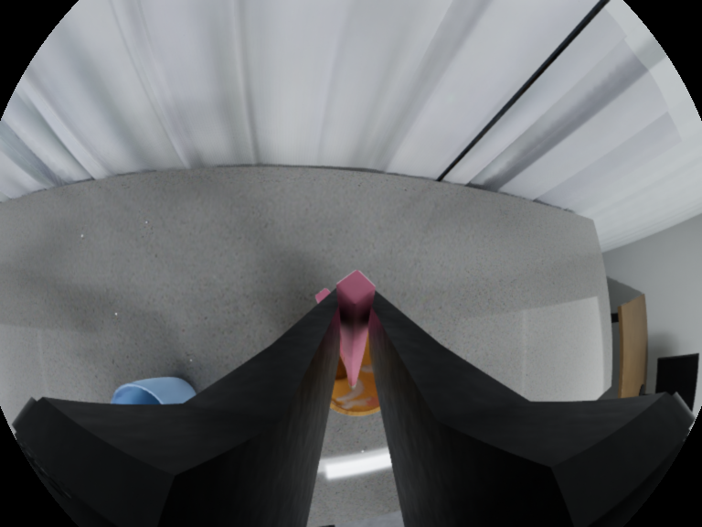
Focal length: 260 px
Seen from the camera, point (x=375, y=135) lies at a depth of 38.6 cm.
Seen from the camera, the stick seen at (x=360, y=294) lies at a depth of 6.4 cm.
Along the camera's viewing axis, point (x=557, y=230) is 50.3 cm out.
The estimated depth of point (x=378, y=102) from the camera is 30.4 cm.
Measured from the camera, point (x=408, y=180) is 41.2 cm away.
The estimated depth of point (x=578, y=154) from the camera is 34.8 cm.
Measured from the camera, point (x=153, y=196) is 30.4 cm away.
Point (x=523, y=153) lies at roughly 43.6 cm from the camera.
